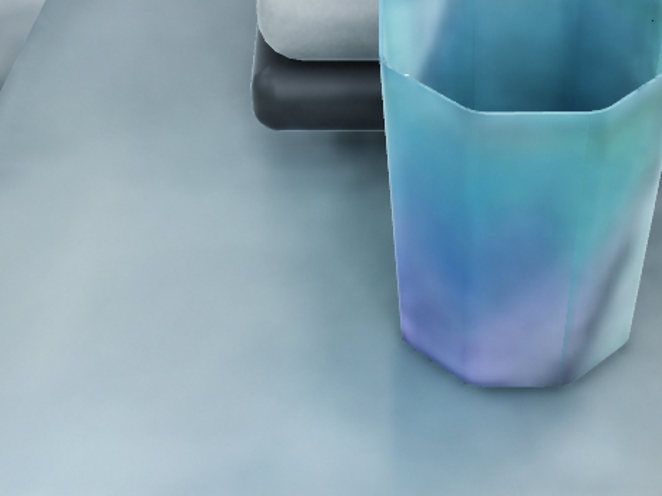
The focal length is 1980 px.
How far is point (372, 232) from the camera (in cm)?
174.2
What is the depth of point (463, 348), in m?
1.564
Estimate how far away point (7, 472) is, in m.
1.530
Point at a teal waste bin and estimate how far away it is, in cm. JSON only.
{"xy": [512, 180], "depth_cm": 143.4}
